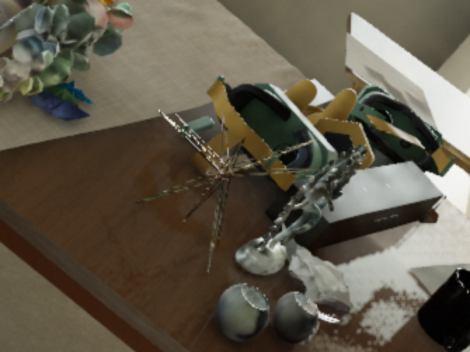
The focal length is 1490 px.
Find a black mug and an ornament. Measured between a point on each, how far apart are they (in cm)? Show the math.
Black mug: pixel (446, 309), depth ≈ 221.3 cm
Ornament: pixel (270, 254), depth ≈ 201.2 cm
Gap across the image ≈ 25.6 cm
Depth gap = 221.3 - 201.2 = 20.1 cm
Distance = sqrt(gap across the image^2 + depth gap^2) = sqrt(25.6^2 + 20.1^2) = 32.5 cm
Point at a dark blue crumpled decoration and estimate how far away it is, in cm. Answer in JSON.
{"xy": [51, 104], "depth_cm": 192.8}
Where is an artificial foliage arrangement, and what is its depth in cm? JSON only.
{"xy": [31, 0], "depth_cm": 196.2}
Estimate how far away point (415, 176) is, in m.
2.495
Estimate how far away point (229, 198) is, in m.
2.116
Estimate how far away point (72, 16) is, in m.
1.920
